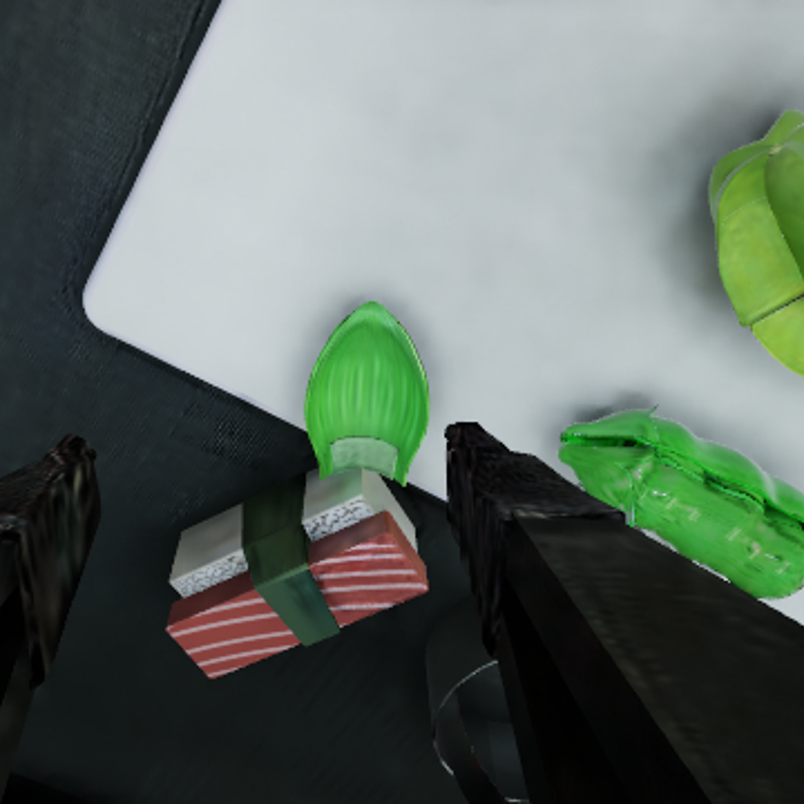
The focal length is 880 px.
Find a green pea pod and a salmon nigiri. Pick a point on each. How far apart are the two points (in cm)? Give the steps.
Green pea pod: pixel (630, 434), depth ≈ 23.2 cm
Salmon nigiri: pixel (351, 548), depth ≈ 24.1 cm
Offset in the image plane ≈ 8.0 cm
Depth offset = 24.1 - 23.2 = 0.9 cm
Straight-line distance = √(offset in the image plane² + depth offset²) = √(8.0² + 0.9²) = 8.1 cm
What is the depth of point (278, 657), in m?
0.314
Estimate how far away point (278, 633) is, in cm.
25.7
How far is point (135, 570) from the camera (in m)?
0.294
